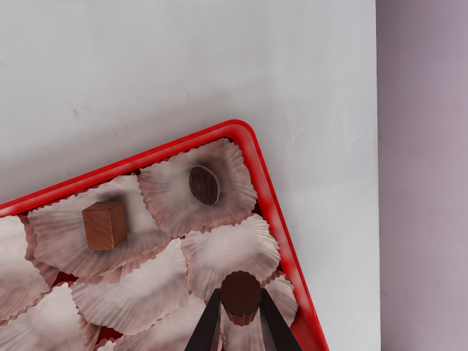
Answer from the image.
Question: Before approaching the brown rectangular chocolate at (x=109, y=233), how far must I move horizontally and vertically to be lined up (mm)? Use signs: + is right and up.
Answer: -96, 27

Question: At what distance from the camera does the white paper cup at (x=46, y=220) appear (mm)?
Answer: 106

Question: How far do you have to raise or lower the gripper, in its own frame, to point straight at the white paper cup at (x=46, y=220) (mm)? Positive means up.
Answer: 37

Question: Relative to my gripper, is the white paper cup at (x=46, y=220) on the left or the right?
Answer: left

Question: How much further along its pointing direction must the tool tip go to reach the level of the brown rectangular chocolate at (x=109, y=233) (mm)?
Answer: 25

